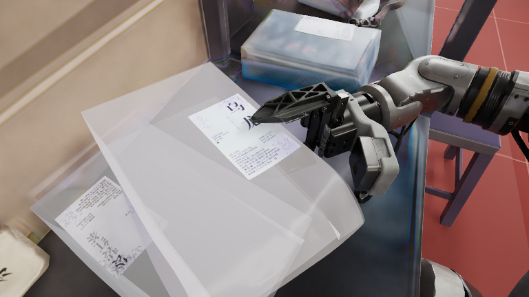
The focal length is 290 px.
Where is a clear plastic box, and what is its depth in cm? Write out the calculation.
Pixel: (166, 137)
Edge pixels: (134, 222), (302, 143)
Size in the image = √((302 - 134)² + (222 - 143)²) = 186 px
Actual size ≈ 16.7 cm
Distance = focal length × actual size / size in the image = 290 × 16.7 / 186 = 26.0 cm
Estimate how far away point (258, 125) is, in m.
0.284
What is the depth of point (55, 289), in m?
0.294
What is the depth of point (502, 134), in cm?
31.0
